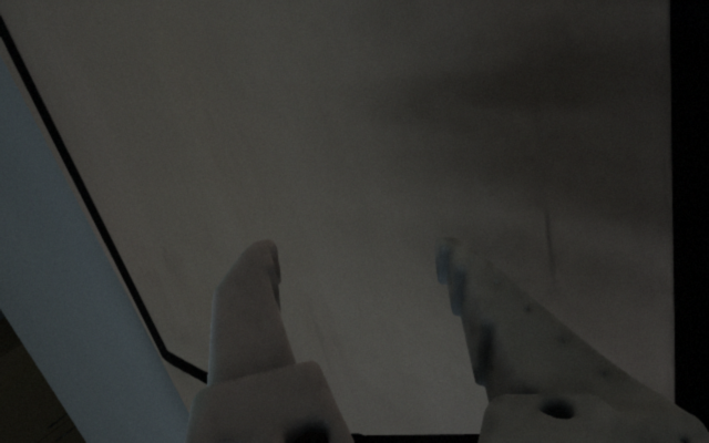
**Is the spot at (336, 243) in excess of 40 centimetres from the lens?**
no

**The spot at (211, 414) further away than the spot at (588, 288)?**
no

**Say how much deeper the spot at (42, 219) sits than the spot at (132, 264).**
The spot at (42, 219) sits 10.2 centimetres further back.

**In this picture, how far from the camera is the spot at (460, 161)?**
Looks like 18.4 centimetres.

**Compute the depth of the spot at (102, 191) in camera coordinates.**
39.1 centimetres or so.

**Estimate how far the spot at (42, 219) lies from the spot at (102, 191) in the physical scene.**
Straight line: 18.1 centimetres.

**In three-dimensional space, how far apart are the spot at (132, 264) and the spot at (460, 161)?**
Approximately 32.1 centimetres.

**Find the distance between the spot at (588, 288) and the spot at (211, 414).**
It comes to 14.4 centimetres.

